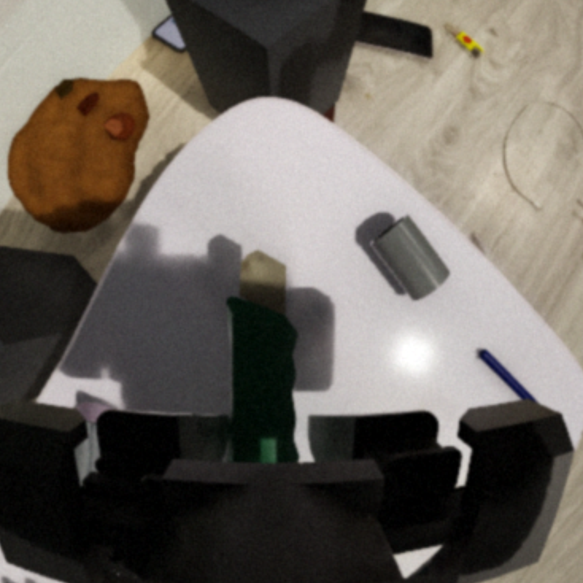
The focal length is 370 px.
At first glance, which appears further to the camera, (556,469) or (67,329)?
(67,329)

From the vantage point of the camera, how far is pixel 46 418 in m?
0.086

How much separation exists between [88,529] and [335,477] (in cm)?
7.2

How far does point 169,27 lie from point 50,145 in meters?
0.300

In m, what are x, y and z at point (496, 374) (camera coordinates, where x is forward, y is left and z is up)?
(0.238, -0.151, -0.061)

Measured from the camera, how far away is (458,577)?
79 mm

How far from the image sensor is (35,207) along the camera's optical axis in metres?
0.411

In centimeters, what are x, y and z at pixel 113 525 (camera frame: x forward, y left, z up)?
(7.8, 4.8, -6.5)

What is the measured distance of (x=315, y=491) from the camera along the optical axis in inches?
2.73

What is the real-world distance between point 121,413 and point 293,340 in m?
0.087

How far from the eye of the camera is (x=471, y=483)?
0.085 metres

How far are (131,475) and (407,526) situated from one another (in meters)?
0.082

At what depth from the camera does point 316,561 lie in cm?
4.6

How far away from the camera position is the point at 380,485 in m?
0.071

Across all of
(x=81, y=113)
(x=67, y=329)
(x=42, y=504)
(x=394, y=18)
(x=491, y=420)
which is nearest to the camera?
(x=42, y=504)

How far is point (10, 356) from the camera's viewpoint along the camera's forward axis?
26.0 centimetres

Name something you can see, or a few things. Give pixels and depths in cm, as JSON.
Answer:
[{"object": "short grey coupler", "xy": [424, 266], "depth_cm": 20.9}, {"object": "orange-brown lumpy toy", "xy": [57, 151], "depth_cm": 39.7}, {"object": "green utility knife", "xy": [254, 366], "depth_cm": 16.3}]
